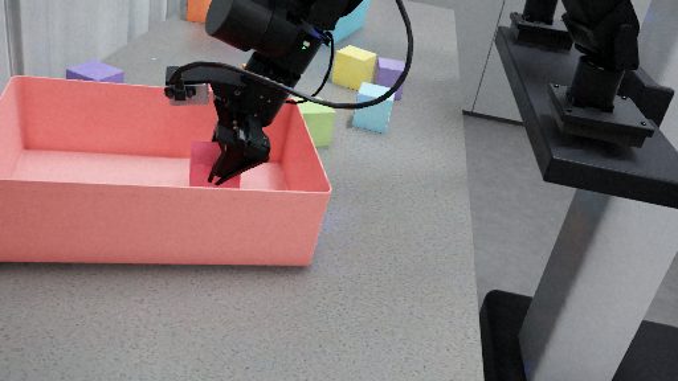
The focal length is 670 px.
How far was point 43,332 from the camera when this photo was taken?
582mm

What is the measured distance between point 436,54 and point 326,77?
85.3 centimetres

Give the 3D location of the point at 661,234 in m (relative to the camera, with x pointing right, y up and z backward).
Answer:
(0.564, -0.078, -1.180)

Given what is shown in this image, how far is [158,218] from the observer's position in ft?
2.15

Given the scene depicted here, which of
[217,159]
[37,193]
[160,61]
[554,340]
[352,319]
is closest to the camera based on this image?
[37,193]

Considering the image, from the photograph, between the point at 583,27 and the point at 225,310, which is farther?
the point at 583,27

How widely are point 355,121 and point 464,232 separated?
1.005ft

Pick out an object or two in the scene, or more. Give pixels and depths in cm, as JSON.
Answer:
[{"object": "yellow block", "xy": [347, 65], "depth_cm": 121.8}]

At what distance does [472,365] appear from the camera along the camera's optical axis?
0.64 m

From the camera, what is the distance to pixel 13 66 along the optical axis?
3.043ft

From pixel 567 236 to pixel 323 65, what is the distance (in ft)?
1.92

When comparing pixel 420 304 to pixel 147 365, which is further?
pixel 420 304

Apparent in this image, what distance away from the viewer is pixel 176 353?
0.59 m

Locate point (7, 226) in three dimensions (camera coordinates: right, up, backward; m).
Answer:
(-0.308, -0.034, -0.626)

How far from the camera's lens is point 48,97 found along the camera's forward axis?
81.0 cm

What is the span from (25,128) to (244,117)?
0.29m

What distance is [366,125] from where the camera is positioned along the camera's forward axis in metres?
1.08

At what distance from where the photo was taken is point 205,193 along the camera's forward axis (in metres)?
0.65
